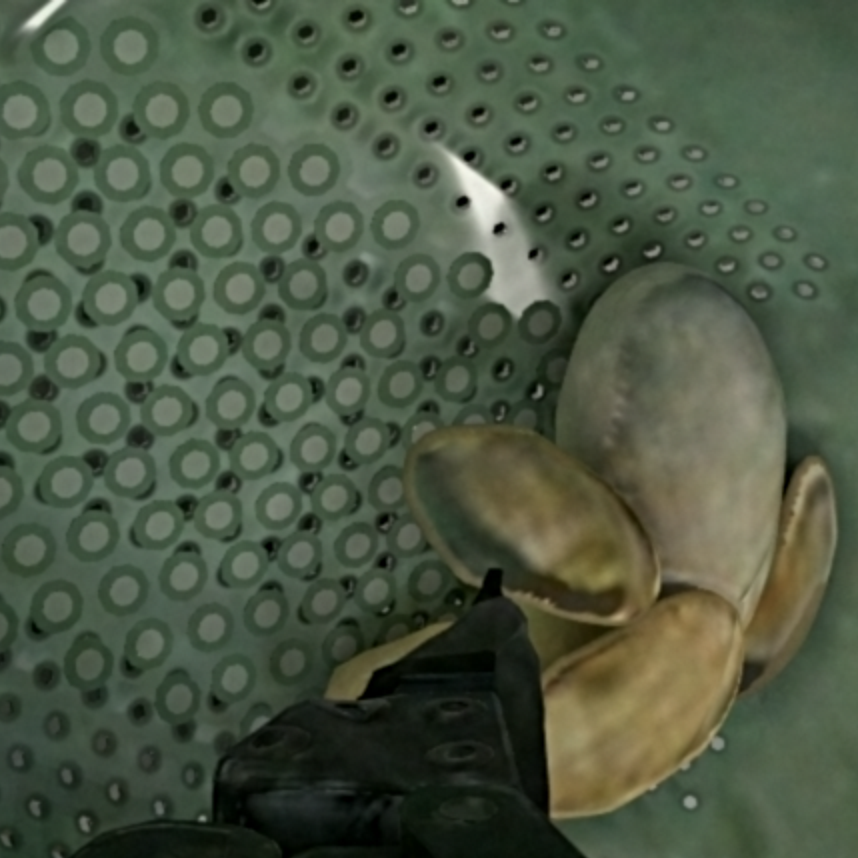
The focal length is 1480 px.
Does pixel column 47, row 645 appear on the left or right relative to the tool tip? Left.
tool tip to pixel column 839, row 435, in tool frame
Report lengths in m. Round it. You'd move 0.04 m to the right, 0.01 m up and 0.10 m forward.
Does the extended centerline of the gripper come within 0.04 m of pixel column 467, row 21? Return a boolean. False
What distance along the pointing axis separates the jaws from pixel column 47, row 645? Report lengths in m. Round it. Approximately 0.05 m.
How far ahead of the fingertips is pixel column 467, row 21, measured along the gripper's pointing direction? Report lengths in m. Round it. About 0.06 m.
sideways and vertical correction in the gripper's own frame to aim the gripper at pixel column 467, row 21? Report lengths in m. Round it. The alignment correction needed for pixel column 467, row 21 in gripper coordinates is 0.03 m to the left and 0.08 m up.
